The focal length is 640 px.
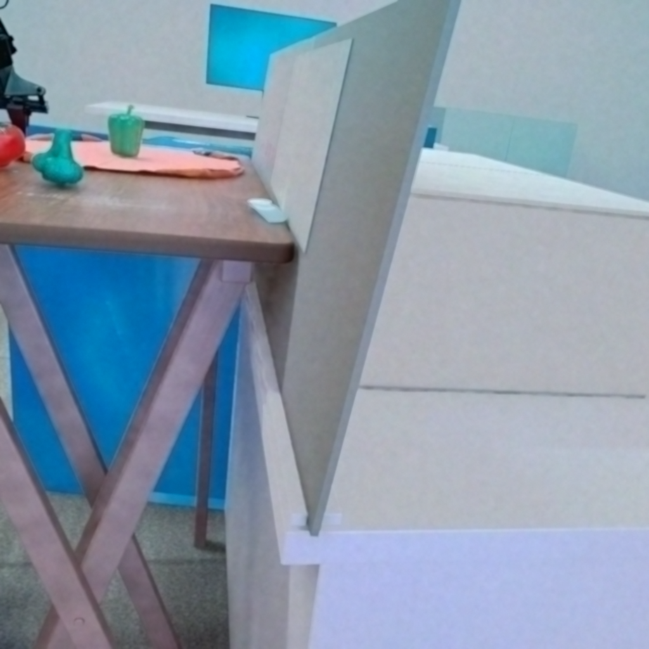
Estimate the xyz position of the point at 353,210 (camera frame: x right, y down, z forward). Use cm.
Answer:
(1.6, -6.5, 36.1)

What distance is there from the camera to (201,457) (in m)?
1.195

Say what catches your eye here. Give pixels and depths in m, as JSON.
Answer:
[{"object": "orange cloth", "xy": [215, 163], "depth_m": 0.917}, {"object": "teal-green vegetable", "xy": [48, 163], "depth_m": 0.590}, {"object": "small pale strip", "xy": [269, 213], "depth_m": 0.594}, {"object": "green bell pepper", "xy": [120, 123], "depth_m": 0.838}]

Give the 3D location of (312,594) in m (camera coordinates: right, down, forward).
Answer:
(-0.007, 0.165, 0.390)

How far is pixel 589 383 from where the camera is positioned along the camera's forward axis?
568 mm

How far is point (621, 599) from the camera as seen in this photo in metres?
0.424

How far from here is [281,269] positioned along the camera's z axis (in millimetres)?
582

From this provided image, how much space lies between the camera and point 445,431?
1.569 ft

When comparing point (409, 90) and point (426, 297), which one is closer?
point (409, 90)

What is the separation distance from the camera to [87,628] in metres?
0.621

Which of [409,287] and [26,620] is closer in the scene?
[409,287]

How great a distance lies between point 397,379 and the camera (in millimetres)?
533

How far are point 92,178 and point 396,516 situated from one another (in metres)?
0.505

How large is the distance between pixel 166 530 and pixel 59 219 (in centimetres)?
97.0

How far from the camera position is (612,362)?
56.4 cm

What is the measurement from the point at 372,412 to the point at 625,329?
9.48 inches

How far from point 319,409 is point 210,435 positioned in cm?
85.6

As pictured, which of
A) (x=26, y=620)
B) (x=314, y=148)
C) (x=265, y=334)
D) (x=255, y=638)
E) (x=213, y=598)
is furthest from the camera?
(x=213, y=598)
